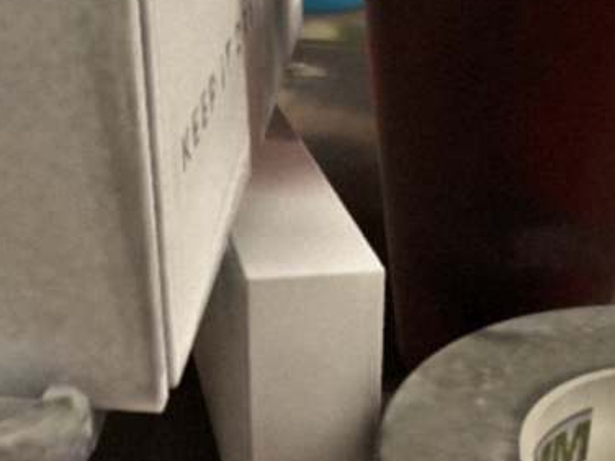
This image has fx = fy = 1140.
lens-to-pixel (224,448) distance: 0.262 m
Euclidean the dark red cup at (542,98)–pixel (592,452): 0.075 m
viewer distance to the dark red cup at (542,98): 0.248 m
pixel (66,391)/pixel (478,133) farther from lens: pixel (478,133)
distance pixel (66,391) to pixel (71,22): 0.055 m
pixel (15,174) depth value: 0.157 m
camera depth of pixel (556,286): 0.275 m
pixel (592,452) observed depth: 0.229 m
